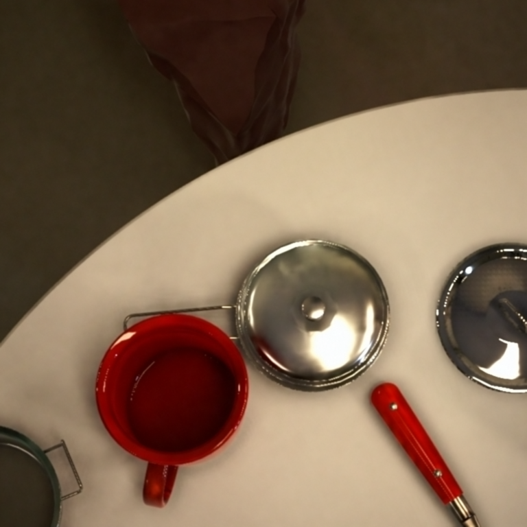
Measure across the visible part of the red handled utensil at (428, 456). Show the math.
Physical span ≈ 1.7 cm
Edges: (415, 465), (437, 450)
Span in the image = √((437 − 415)² + (465 − 450)²) = 27 px
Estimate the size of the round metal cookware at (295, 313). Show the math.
Physical span ≈ 9.6 cm
Edges: (238, 313), (389, 313)
Span in the image = 389 − 238 = 151 px
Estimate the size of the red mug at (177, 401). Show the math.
Physical span ≈ 9.3 cm
Edges: (137, 322), (208, 460)
Span in the image = √((208 − 137)² + (460 − 322)²) = 155 px
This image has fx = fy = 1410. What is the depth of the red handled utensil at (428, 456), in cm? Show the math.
Distance from the camera = focal length × physical span / span in the image = 1410 × 1.7 / 27 = 88.8 cm
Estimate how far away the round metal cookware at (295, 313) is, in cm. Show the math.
Distance from the camera = focal length × physical span / span in the image = 1410 × 9.6 / 151 = 89.6 cm
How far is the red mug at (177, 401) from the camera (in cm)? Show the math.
Distance from the camera = focal length × physical span / span in the image = 1410 × 9.3 / 155 = 84.6 cm
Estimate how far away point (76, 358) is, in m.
0.93
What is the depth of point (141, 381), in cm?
92.0
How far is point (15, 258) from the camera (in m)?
1.70
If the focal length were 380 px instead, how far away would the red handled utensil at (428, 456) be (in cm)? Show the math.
Distance from the camera = focal length × physical span / span in the image = 380 × 1.7 / 27 = 23.9 cm
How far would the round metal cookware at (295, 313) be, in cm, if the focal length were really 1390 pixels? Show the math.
Distance from the camera = focal length × physical span / span in the image = 1390 × 9.6 / 151 = 88.4 cm
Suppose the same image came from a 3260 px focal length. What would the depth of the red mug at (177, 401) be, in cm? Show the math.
Distance from the camera = focal length × physical span / span in the image = 3260 × 9.3 / 155 = 195.6 cm
